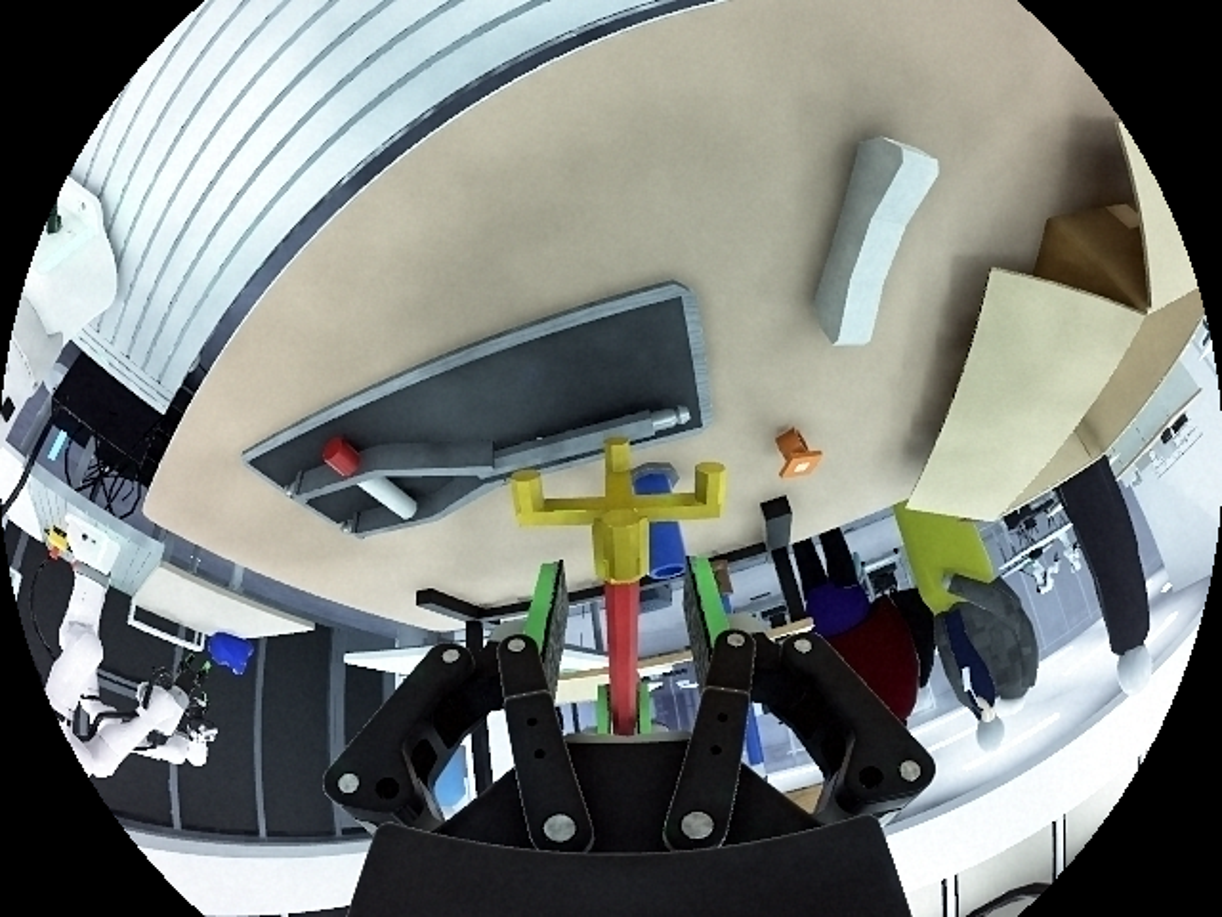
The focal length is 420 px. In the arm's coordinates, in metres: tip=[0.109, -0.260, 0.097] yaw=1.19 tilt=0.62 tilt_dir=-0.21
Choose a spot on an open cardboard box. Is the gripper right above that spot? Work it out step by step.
Open cardboard box: pixel (1053, 390)
Going straight down, the gripper lands at: (617, 536)
Error right in the picture ≈ 0.331 m
Error up in the picture ≈ 0.018 m
Picture right, in the arm's axes = (cos(yaw), sin(yaw)) = (cos(1.19), sin(1.19)) = (0.372, 0.928)
Picture up, in the arm's axes = (-sin(yaw), cos(yaw)) = (-0.928, 0.372)
Move = error right × picture right + error up × picture up = 0.331 × (0.372, 0.928) + 0.018 × (-0.928, 0.372) = (0.106, 0.314) m
Target = tip + move = (0.109, -0.260) + (0.106, 0.314) = (0.215, 0.054) m
Length of the move = √(0.106² + 0.314²) = 0.331 m
Lined up (within 0.02 m)? 0.331 ≥ 0.02, so no
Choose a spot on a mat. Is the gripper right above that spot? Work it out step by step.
Mat: pixel (579, 386)
Going straight down, the gripper lands at: (617, 536)
Error right in the picture ≈ -0.008 m
Error up in the picture ≈ -0.025 m, ignoring height (the point only appears above the landing spot because of the viewpoint)
Picture right, in the arm's axes = (cos(yaw), sin(yaw)) = (cos(1.19), sin(1.19)) = (0.372, 0.928)
Picture up, in the arm's axes = (-sin(yaw), cos(yaw)) = (-0.928, 0.372)
Move = error right × picture right + error up × picture up = -0.008 × (0.372, 0.928) + (-0.025) × (-0.928, 0.372) = (0.020, -0.017) m
Target = tip + move = (0.109, -0.260) + (0.020, -0.017) = (0.129, -0.277) m
Length of the move = √(0.020² + (-0.017)²) = 0.026 m
Lined up (within 0.02 m)? 0.026 ≥ 0.02, so no
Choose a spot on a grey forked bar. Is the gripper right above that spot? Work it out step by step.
Grey forked bar: pixel (493, 467)
Going straight down, the gripper lands at: (617, 536)
Error right in the picture ≈ -0.070 m
Error up in the picture ≈ -0.067 m, ignoring height (the point only appears above the landing spot because of the viewpoint)
Picture right, in the arm's axes = (cos(yaw), sin(yaw)) = (cos(1.19), sin(1.19)) = (0.372, 0.928)
Picture up, in the arm's axes = (-sin(yaw), cos(yaw)) = (-0.928, 0.372)
Move = error right × picture right + error up × picture up = -0.070 × (0.372, 0.928) + (-0.067) × (-0.928, 0.372) = (0.036, -0.090) m
Target = tip + move = (0.109, -0.260) + (0.036, -0.090) = (0.145, -0.350) m
Length of the move = √(0.036² + (-0.090)²) = 0.097 m
Lined up (within 0.02 m)? 0.097 ≥ 0.02, so no
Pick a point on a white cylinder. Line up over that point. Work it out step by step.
White cylinder: pixel (400, 505)
Going straight down, the gripper lands at: (617, 536)
Error right in the picture ≈ -0.161 m
Error up in the picture ≈ -0.107 m, ignoring height (the point only appears above the landing spot because of the viewpoint)
Picture right, in the arm's axes = (cos(yaw), sin(yaw)) = (cos(1.19), sin(1.19)) = (0.372, 0.928)
Picture up, in the arm's axes = (-sin(yaw), cos(yaw)) = (-0.928, 0.372)
Move = error right × picture right + error up × picture up = -0.161 × (0.372, 0.928) + (-0.107) × (-0.928, 0.372) = (0.039, -0.189) m
Target = tip + move = (0.109, -0.260) + (0.039, -0.189) = (0.148, -0.449) m
Length of the move = √(0.039² + (-0.189)²) = 0.193 m
Lined up to begin with (within 0.02 m)? 0.193 ≥ 0.02, so no
